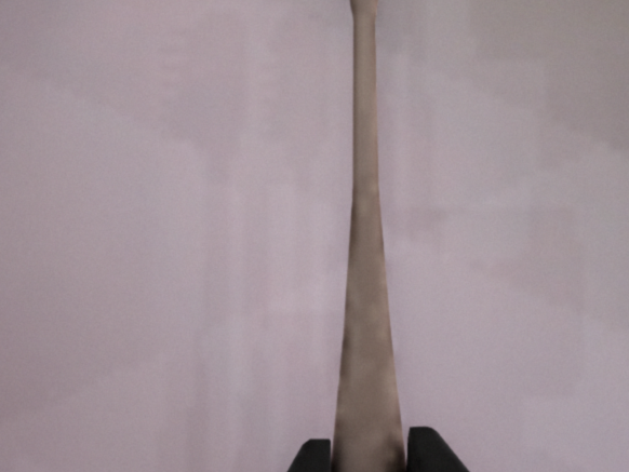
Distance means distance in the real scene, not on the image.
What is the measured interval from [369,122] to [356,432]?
4.1 centimetres

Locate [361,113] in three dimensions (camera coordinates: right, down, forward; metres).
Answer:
(0.006, -0.017, 0.124)

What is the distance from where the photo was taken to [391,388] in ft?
0.38

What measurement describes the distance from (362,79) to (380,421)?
46mm

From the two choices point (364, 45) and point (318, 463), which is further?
point (364, 45)

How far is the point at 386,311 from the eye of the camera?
4.64 inches

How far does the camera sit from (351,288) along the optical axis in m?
0.12

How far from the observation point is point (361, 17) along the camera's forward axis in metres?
0.13

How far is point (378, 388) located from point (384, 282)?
0.54 inches

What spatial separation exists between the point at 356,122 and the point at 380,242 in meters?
0.02

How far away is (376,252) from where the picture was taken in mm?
119

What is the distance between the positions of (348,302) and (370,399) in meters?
0.01

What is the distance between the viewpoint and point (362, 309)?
4.62 inches

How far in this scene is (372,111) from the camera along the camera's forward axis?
0.12 metres

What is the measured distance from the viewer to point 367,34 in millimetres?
127

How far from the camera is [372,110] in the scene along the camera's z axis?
0.12 metres

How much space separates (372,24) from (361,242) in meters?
0.03

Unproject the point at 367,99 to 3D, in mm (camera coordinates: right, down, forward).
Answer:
(7, -19, 124)

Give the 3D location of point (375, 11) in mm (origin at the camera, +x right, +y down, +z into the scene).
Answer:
(9, -32, 128)
